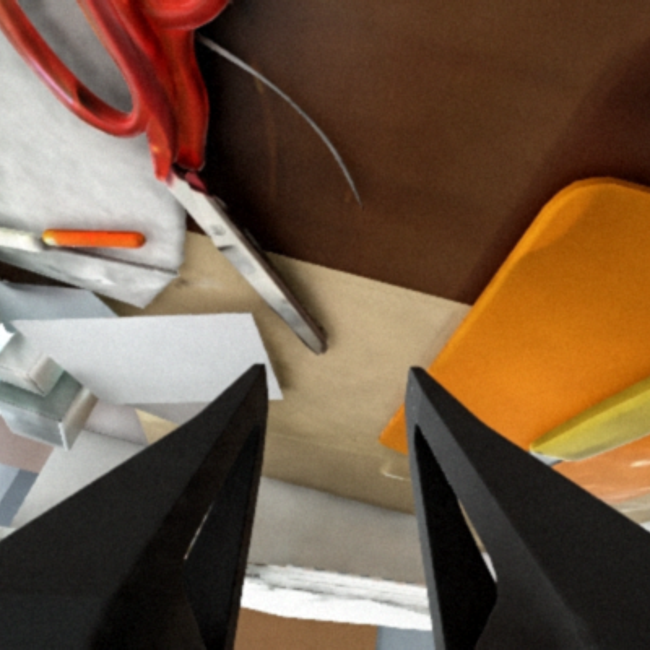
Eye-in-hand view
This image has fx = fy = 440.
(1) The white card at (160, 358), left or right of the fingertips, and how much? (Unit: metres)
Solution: The side-to-side move that centers the gripper on the white card at (160, 358) is 0.092 metres left.
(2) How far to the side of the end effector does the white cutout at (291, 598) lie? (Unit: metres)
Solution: Compared with the fingertips, the white cutout at (291, 598) sits off to the side by 0.025 metres left.
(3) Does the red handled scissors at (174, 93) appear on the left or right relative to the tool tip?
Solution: With the gripper as reference, the red handled scissors at (174, 93) sits to the left.
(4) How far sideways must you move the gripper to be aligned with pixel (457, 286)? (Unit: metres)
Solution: Taken left-right from the claw, pixel (457, 286) is located 0.049 metres right.
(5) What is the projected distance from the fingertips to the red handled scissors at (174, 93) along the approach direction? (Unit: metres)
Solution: The along-axis distance from the fingertips to the red handled scissors at (174, 93) works out to 0.049 metres.
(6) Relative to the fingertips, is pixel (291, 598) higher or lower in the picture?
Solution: Pixel (291, 598) is lower in the picture.
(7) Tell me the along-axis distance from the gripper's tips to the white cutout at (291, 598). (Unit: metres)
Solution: Moving straight along its axis, the tool tip reaches the level of the white cutout at (291, 598) after 0.072 metres.
